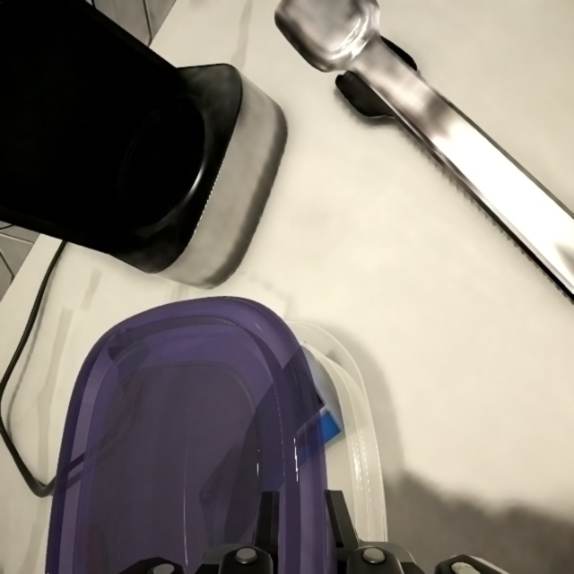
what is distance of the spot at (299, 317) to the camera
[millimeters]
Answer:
272 mm.
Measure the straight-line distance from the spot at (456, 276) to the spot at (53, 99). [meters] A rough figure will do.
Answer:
0.28 m.
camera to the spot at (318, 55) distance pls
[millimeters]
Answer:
213 mm.
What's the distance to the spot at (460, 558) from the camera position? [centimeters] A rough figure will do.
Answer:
10 cm.
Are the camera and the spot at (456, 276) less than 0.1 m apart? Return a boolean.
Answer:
False
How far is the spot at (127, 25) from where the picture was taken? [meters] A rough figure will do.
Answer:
0.44 m.
